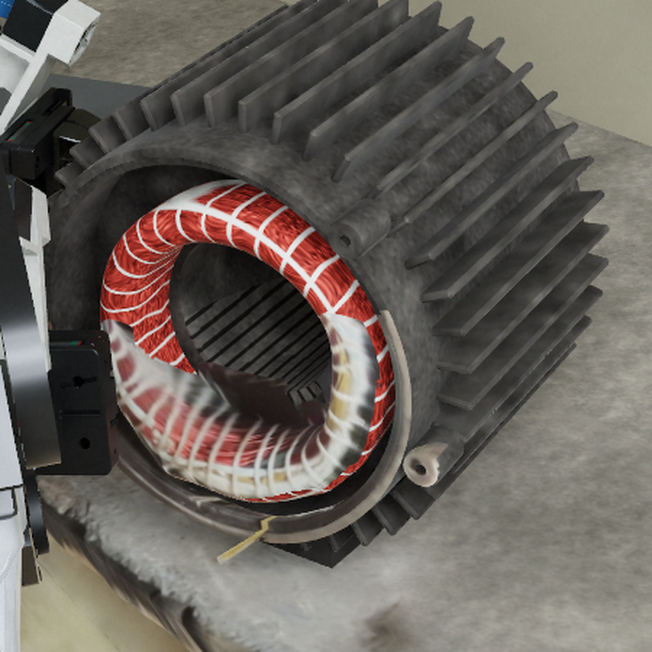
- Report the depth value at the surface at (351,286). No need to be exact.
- 94 cm.
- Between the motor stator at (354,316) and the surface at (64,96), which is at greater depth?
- The surface at (64,96).
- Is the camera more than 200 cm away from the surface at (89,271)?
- Nope.
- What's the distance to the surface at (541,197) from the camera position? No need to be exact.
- 101 cm.
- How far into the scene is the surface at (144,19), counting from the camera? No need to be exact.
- 182 cm.
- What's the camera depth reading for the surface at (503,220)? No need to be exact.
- 100 cm.
